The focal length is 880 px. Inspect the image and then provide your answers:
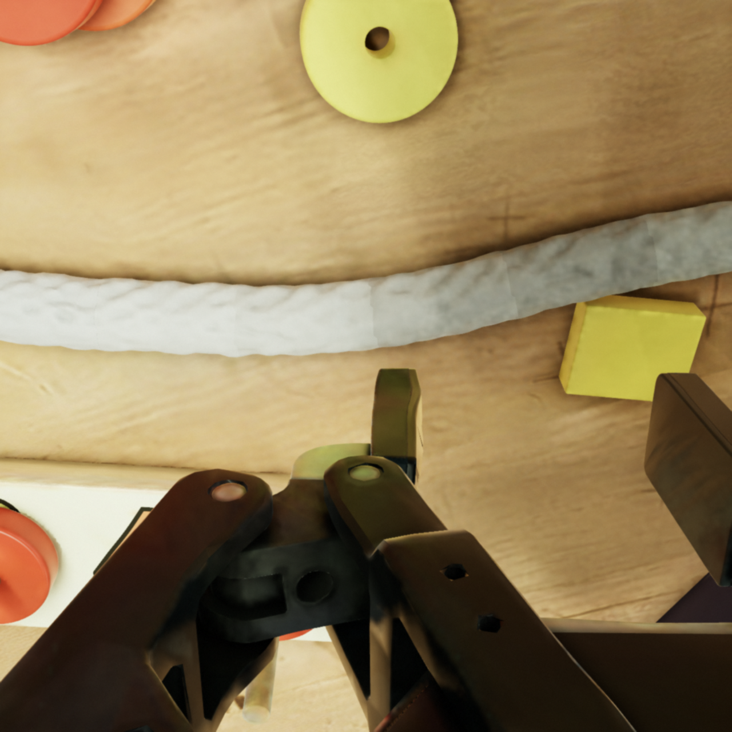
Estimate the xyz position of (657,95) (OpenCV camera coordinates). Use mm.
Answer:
(71, -66, 214)

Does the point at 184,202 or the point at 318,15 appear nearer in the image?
the point at 318,15

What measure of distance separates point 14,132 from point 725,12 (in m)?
0.174

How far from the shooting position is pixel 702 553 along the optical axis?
14.4 centimetres

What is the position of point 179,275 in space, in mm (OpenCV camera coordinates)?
(-50, -24, 235)

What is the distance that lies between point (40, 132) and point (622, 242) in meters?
0.147

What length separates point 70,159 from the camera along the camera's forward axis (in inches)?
8.74

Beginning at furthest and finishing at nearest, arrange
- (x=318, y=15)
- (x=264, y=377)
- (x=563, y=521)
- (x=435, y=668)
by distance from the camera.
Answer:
(x=563, y=521) → (x=264, y=377) → (x=318, y=15) → (x=435, y=668)

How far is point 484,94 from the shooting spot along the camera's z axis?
0.214 meters

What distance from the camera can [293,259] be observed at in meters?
0.233

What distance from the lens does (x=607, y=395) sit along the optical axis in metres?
0.238

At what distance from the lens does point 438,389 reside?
0.820ft

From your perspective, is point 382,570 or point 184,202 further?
point 184,202

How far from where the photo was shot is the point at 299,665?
0.296m

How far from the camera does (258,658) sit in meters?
0.121

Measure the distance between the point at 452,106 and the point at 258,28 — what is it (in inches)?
1.97

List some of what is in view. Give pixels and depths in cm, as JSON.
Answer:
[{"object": "yellow ring", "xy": [329, 58], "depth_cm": 20.1}, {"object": "white rope", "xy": [398, 297], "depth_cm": 22.3}, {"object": "yellow block", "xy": [631, 347], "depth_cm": 23.2}]

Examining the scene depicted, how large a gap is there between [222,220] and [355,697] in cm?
17.2
